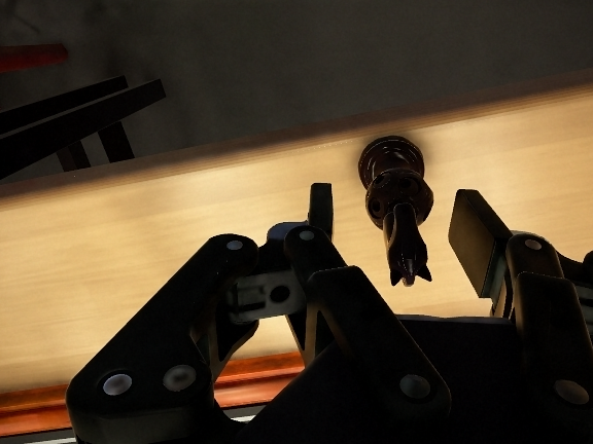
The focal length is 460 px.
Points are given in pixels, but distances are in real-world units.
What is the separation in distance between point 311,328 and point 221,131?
1.178m

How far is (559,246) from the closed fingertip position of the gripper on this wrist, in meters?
0.112

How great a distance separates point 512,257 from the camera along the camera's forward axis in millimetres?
117

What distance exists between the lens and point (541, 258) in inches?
4.53

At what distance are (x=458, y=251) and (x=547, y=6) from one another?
3.727 feet

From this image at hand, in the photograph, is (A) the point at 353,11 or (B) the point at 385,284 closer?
(B) the point at 385,284

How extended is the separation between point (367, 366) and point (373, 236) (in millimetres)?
158

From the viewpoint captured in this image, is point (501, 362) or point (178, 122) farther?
point (178, 122)

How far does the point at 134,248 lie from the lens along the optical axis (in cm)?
24.7

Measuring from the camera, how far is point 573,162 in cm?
20.6

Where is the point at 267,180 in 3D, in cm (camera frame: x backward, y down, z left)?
(-22.4, -2.0, 1.4)

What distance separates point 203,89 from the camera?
1.195 m

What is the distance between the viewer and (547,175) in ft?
0.687

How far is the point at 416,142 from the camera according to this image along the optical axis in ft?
0.686

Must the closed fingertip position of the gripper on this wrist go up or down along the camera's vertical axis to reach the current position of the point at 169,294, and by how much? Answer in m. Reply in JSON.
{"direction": "down", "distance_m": 0.021}

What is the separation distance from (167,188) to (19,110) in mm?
739

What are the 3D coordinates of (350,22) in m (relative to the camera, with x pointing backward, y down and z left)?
(-1.093, -0.474, -0.129)

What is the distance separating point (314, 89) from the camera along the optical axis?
1167 mm

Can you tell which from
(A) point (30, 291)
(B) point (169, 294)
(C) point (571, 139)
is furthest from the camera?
(A) point (30, 291)

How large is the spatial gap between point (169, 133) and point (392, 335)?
49.20 inches

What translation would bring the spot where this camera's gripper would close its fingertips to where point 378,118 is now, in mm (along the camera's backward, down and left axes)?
(-54, -44, -5)

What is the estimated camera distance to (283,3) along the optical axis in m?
1.091

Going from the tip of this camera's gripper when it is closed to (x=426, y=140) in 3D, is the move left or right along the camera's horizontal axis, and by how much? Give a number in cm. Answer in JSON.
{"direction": "right", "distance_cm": 2.5}

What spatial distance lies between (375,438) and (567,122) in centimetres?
18.4

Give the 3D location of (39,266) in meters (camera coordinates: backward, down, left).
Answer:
(-0.258, 0.024, 0.139)

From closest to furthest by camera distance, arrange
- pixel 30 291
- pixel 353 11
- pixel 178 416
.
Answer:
1. pixel 178 416
2. pixel 30 291
3. pixel 353 11
